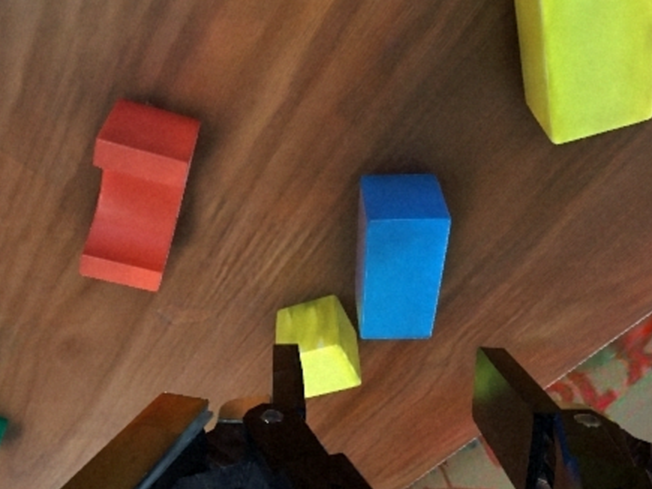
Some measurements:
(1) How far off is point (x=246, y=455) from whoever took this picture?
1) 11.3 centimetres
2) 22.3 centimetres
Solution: 1
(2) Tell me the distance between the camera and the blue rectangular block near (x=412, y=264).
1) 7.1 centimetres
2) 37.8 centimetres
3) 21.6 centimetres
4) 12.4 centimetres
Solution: 3
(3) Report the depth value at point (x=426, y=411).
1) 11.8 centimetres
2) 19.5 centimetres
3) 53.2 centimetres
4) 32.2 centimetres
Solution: 4
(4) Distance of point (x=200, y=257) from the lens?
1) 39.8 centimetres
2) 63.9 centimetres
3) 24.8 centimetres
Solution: 3
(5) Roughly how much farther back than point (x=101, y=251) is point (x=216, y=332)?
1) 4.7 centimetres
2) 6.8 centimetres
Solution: 2
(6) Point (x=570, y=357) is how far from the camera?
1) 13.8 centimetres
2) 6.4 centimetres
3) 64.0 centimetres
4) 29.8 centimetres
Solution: 4
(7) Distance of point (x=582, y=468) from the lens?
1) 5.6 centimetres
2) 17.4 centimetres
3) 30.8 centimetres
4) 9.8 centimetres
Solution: 4
